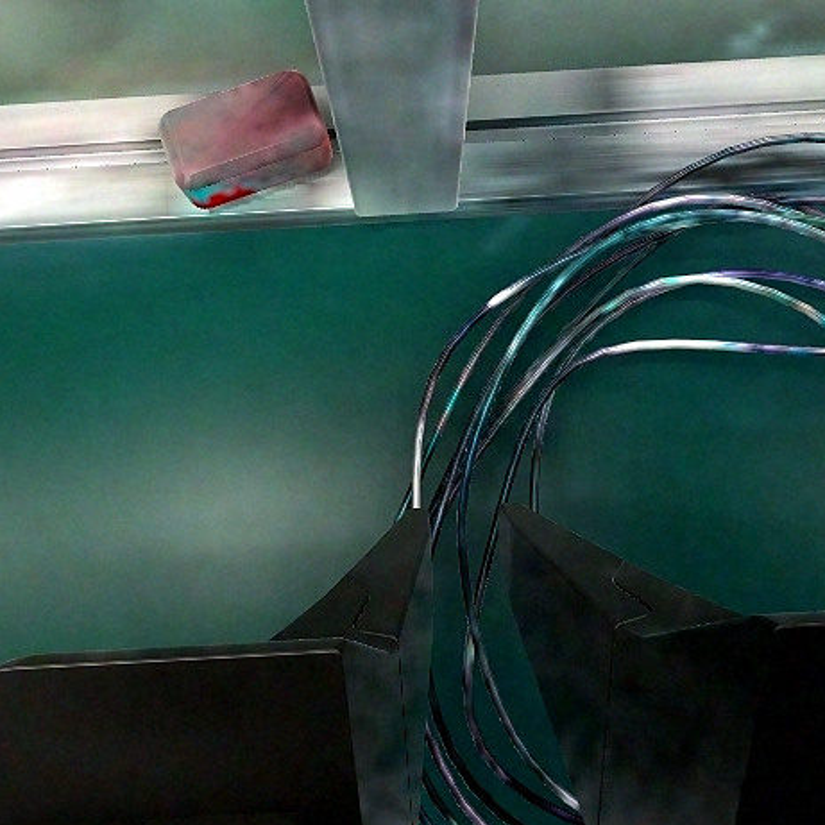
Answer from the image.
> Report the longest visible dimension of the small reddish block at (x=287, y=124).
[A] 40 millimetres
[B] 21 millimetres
A
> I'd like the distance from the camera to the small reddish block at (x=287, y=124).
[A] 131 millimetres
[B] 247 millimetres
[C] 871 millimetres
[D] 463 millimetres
A
